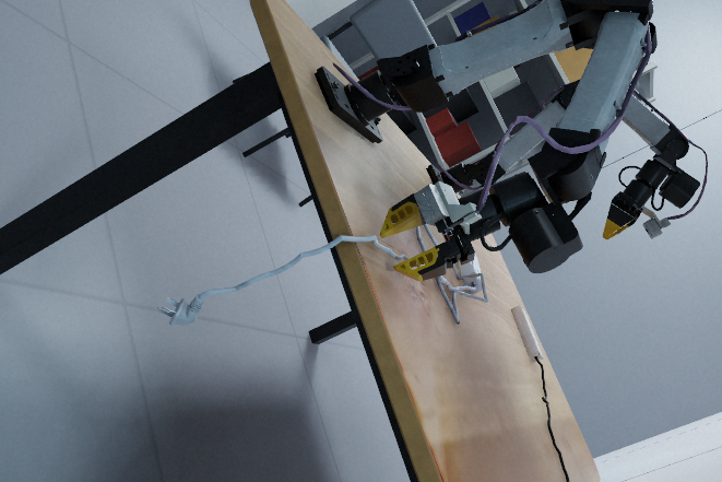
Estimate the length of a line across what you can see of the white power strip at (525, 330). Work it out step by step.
Physical size ≈ 15.5 cm
Edges: (516, 307), (536, 357)
Apparent size = √((536 - 516)² + (357 - 307)²) = 54 px
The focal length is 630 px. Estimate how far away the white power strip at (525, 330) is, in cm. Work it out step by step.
Depth = focal length · physical size / apparent size = 630 · 15.5 / 54 = 180.8 cm
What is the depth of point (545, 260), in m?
0.75
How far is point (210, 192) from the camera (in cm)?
209.2
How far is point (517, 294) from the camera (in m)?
2.11
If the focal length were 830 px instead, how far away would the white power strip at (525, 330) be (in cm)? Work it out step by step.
Depth = focal length · physical size / apparent size = 830 · 15.5 / 54 = 238.2 cm
